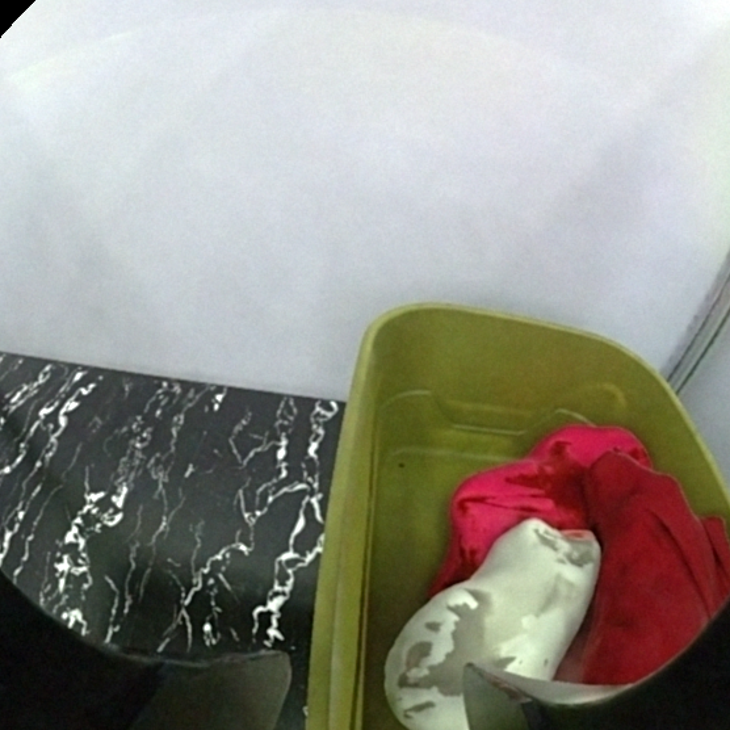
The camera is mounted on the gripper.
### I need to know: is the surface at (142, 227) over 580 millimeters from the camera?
no

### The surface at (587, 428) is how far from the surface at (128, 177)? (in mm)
540

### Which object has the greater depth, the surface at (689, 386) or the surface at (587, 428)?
surface at (689, 386)

